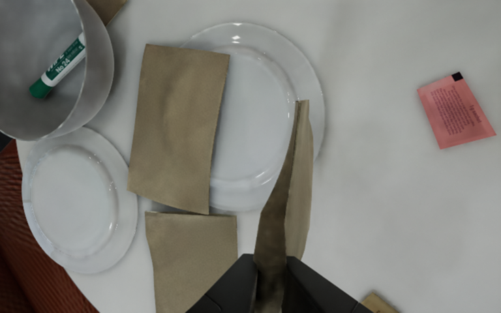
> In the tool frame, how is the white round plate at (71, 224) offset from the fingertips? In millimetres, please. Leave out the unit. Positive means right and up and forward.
(-218, -102, 289)
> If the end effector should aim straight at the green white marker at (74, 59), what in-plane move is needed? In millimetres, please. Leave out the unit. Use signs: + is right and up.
(-191, 94)
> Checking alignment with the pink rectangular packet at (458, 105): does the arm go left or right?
right
